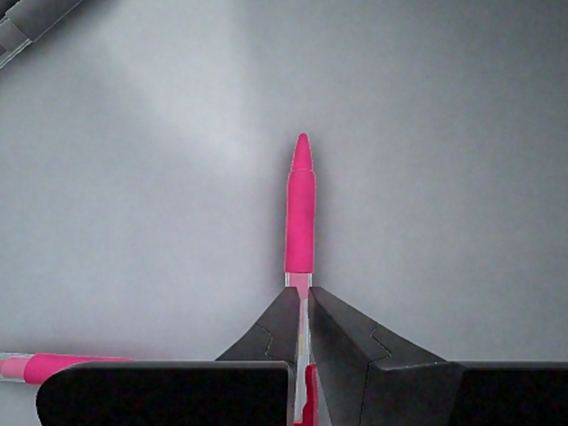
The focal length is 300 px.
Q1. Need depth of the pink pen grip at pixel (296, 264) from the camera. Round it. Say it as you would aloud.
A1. eleven centimetres

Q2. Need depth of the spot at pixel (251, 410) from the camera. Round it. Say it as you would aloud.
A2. three centimetres

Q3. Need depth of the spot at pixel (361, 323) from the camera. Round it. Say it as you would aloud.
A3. seven centimetres

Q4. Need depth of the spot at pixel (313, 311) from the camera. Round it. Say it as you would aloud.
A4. nine centimetres

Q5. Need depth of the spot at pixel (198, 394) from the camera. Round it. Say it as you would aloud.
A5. three centimetres

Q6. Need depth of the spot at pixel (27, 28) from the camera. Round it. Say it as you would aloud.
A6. thirteen centimetres

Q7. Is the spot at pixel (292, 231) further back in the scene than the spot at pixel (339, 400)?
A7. yes

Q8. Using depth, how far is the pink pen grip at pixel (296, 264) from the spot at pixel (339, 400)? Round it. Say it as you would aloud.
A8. five centimetres

